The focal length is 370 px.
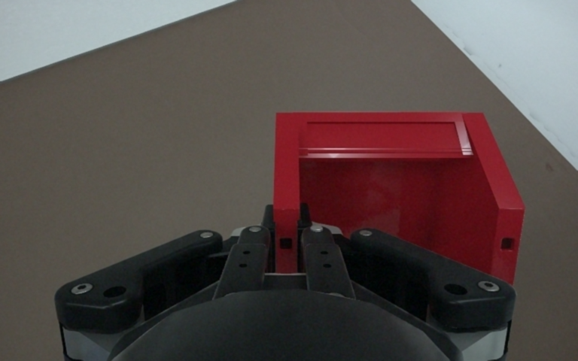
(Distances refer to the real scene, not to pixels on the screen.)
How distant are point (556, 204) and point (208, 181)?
39.6cm

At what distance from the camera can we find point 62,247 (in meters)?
0.32

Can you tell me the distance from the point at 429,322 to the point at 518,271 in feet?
1.15

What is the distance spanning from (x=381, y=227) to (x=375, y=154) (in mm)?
70

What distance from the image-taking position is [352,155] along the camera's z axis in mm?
187

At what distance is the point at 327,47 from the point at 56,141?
32.0cm

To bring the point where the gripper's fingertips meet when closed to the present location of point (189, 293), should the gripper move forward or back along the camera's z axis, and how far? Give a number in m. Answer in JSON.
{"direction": "back", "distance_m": 0.050}

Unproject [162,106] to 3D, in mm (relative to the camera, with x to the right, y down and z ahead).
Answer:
(-133, -78, 390)

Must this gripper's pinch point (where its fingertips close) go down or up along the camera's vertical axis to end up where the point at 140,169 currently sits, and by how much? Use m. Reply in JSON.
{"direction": "up", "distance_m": 0.033}

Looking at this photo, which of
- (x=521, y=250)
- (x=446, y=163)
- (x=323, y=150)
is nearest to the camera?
(x=323, y=150)

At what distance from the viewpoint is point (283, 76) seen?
17.08 inches

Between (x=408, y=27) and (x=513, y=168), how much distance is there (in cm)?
23.0

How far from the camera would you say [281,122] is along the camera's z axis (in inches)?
7.64

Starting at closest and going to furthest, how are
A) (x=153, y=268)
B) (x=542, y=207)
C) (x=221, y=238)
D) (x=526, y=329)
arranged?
(x=153, y=268) → (x=221, y=238) → (x=526, y=329) → (x=542, y=207)

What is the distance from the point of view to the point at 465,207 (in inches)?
7.67

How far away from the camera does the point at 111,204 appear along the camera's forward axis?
341 millimetres

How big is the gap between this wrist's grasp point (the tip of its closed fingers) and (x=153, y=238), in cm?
18.9

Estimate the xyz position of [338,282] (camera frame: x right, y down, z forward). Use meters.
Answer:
(0.013, 0.028, 0.100)

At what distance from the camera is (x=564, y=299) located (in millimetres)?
384

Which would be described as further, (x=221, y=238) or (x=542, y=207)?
(x=542, y=207)

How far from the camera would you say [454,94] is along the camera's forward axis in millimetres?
470

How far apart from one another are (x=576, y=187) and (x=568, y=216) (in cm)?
4.4

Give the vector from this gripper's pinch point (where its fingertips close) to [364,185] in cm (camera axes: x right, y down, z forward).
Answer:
(4.9, -1.9, 3.8)

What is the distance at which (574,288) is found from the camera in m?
0.39

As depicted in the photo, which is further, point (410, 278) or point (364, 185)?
point (364, 185)

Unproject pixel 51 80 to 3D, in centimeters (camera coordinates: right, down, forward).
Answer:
(-24.3, -10.3, 37.9)

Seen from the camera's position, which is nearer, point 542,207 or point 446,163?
point 446,163
